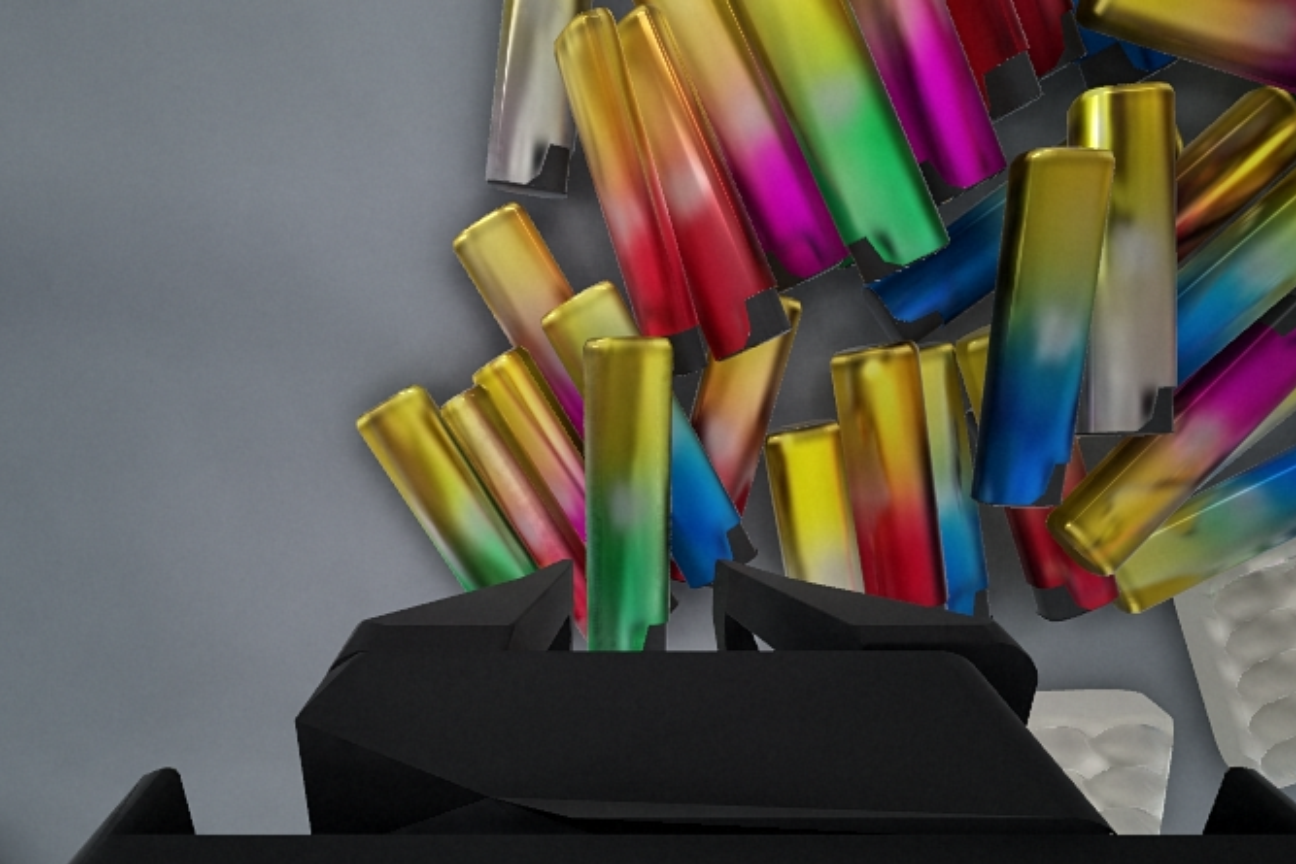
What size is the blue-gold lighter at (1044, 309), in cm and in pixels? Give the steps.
True span ≈ 8.0 cm
Opposite edges: (1021, 506), (1064, 147)
Span in pixels = √((1064 − 1021)² + (506 − 147)²) = 362 px
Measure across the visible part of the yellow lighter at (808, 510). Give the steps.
True span ≈ 2.0 cm
Opposite edges: (775, 516), (850, 504)
Span in pixels = √((850 − 775)² + (516 − 504)²) = 76 px
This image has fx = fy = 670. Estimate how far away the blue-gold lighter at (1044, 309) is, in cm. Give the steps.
Distance from the camera = focal length × true span / span in pixels = 670 × 8.0 / 362 = 14.8 cm
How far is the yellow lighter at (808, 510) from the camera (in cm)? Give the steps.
Distance from the camera = focal length × true span / span in pixels = 670 × 2.0 / 76 = 17.6 cm
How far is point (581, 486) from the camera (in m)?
0.170
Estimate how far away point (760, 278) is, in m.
0.153
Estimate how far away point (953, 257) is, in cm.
16.8
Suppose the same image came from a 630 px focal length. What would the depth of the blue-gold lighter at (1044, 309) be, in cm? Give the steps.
Distance from the camera = focal length × true span / span in pixels = 630 × 8.0 / 362 = 13.9 cm
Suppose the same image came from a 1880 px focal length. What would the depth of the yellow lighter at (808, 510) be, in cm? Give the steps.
Distance from the camera = focal length × true span / span in pixels = 1880 × 2.0 / 76 = 49.5 cm
